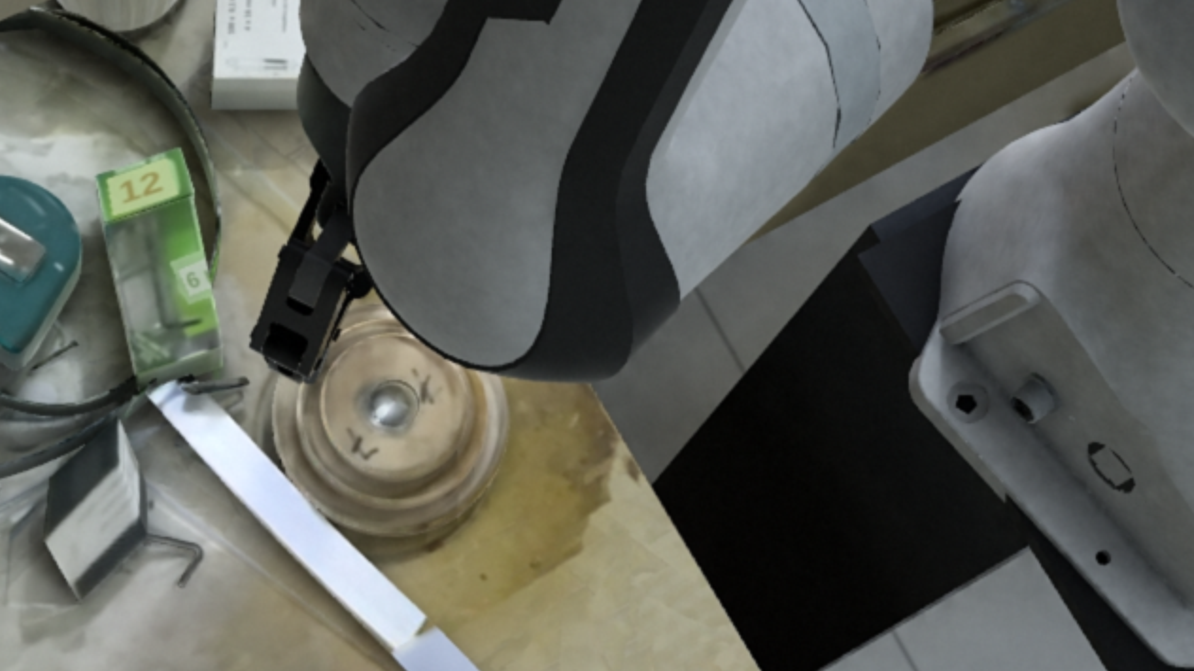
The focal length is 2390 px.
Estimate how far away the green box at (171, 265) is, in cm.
94.1
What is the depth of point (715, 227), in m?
0.619
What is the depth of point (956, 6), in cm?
133.1
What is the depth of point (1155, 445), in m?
0.852
